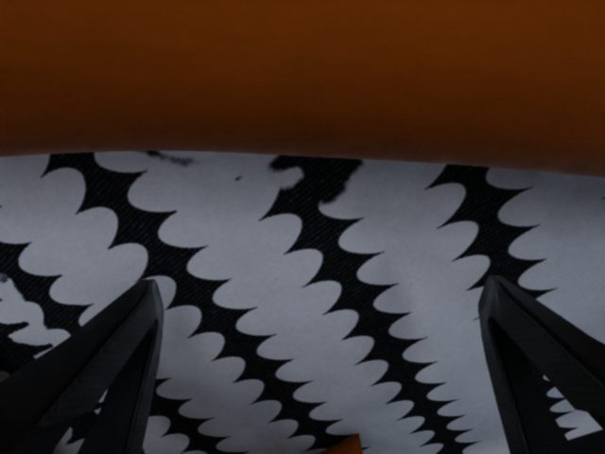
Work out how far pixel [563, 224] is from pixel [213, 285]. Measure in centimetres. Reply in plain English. 16.1 cm
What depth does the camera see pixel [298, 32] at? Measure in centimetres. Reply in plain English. It's 6.3 cm away.
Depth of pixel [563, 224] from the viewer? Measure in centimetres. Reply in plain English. Pixel [563, 224] sits about 19.6 cm away.
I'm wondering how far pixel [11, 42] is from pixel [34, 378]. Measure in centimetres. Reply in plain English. ~6.0 cm
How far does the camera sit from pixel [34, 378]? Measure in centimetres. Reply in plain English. It's about 8.4 cm away.
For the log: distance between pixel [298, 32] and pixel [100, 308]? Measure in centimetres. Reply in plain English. roughly 19.2 cm
